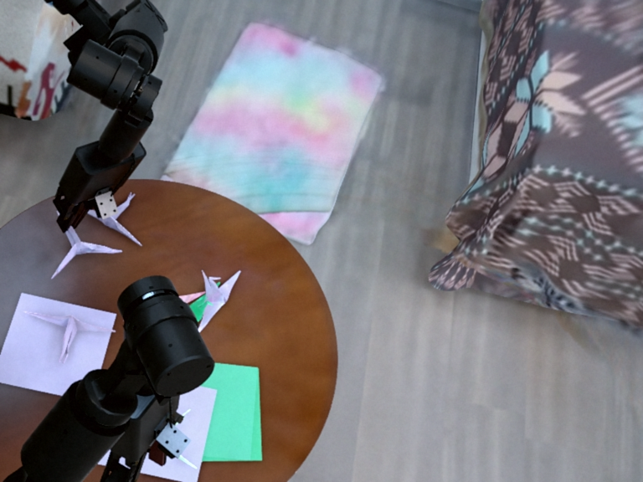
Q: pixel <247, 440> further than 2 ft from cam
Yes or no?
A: yes
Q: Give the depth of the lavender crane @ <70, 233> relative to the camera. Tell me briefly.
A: It's 4.8 ft away.
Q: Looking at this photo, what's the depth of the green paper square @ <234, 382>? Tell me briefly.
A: That's 4.8 ft.
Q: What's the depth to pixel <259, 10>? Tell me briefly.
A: 8.7 ft from the camera.
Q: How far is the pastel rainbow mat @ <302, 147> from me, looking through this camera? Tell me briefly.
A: Close to 8.0 ft.
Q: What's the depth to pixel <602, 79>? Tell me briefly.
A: About 6.9 ft from the camera.
